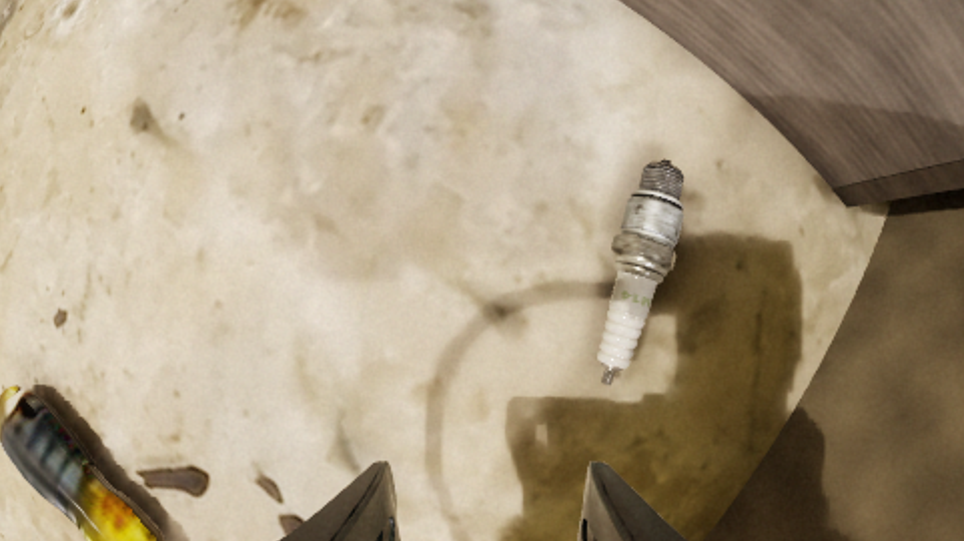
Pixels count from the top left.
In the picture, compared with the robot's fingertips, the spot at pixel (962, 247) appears higher.
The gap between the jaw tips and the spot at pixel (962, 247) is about 196 mm.
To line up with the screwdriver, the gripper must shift left.
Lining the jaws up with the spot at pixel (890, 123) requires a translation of 131 mm right and 89 mm up.
